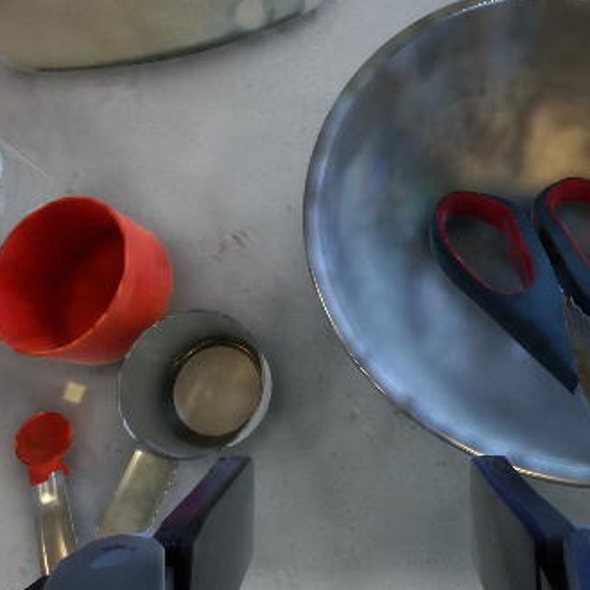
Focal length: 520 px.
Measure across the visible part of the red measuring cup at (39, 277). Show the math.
Actual size ~ 7.1 cm
Endpoints: (7, 347), (77, 195)
Size in pixels = sqrt((77 - 7)**2 + (347 - 195)**2) = 167 px
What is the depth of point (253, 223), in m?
0.27
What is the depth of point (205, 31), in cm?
28.7
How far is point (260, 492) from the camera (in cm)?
23.0
